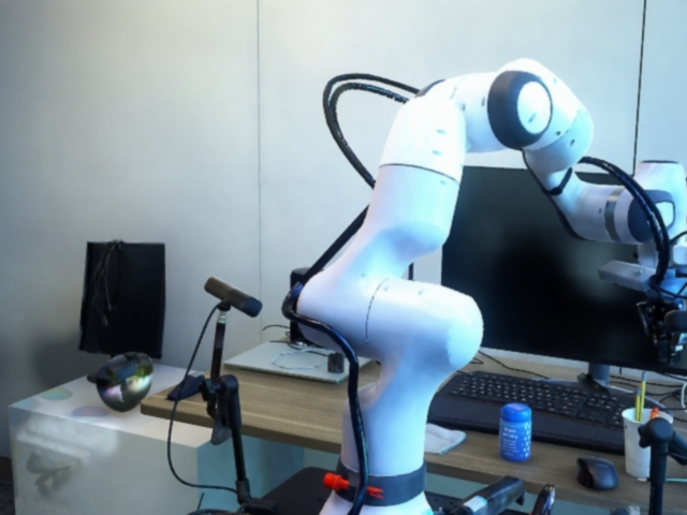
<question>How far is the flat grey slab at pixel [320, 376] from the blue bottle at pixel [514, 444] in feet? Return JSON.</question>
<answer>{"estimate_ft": 2.0}</answer>
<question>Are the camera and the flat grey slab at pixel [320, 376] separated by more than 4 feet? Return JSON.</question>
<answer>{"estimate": true}</answer>
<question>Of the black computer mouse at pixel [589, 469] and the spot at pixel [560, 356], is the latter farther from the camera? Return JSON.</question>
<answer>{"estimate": true}</answer>
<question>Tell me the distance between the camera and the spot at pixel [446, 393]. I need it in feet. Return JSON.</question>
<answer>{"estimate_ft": 6.9}</answer>
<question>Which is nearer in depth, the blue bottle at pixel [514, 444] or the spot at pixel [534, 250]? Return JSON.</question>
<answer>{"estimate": "blue bottle at pixel [514, 444]"}</answer>
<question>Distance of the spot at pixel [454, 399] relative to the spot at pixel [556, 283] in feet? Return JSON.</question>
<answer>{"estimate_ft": 1.2}</answer>
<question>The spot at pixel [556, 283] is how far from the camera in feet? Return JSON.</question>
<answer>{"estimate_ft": 7.0}</answer>
